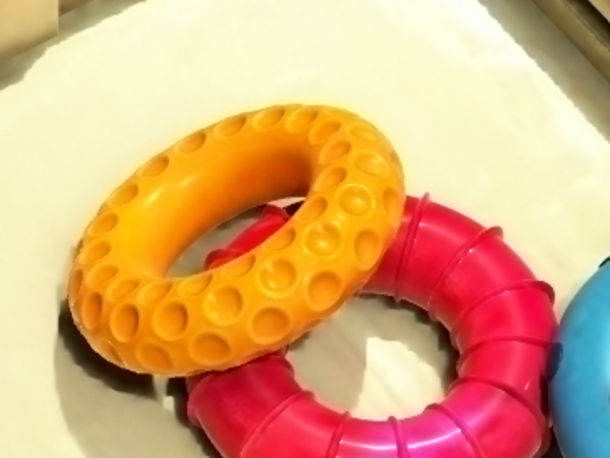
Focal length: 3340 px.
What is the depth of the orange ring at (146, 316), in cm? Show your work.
Physical span ≈ 8.8 cm
Edge pixels: (85, 335), (390, 142)
Apparent span = √((390 - 85)² + (335 - 142)²) = 361 px
Distance = focal length × physical span / apparent span = 3340 × 8.8 / 361 = 81.4 cm
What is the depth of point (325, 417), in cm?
80.1
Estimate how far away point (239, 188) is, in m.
0.843
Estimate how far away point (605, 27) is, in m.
0.894
